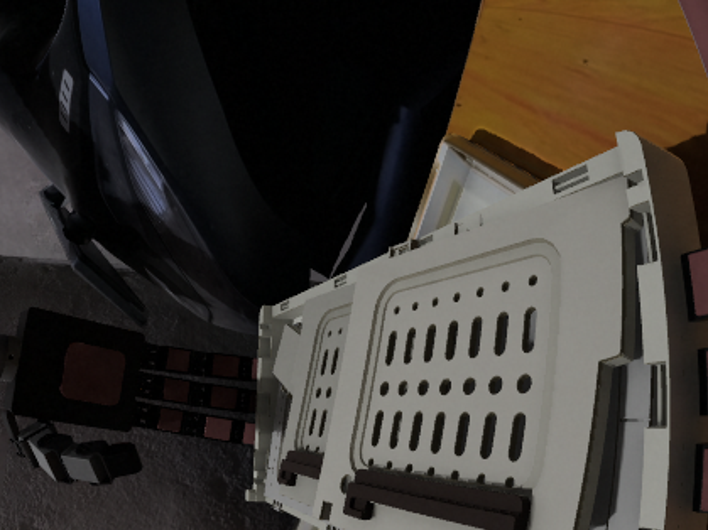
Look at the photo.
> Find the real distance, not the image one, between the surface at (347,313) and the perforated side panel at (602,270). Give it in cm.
About 24.6cm.
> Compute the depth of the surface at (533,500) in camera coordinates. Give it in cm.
About 21.3cm.
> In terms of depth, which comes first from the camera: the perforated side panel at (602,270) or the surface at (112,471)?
The perforated side panel at (602,270).
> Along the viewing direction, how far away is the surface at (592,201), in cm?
About 24.2cm.
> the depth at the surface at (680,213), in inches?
About 8.3in.
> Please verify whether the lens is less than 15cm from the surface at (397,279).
No.
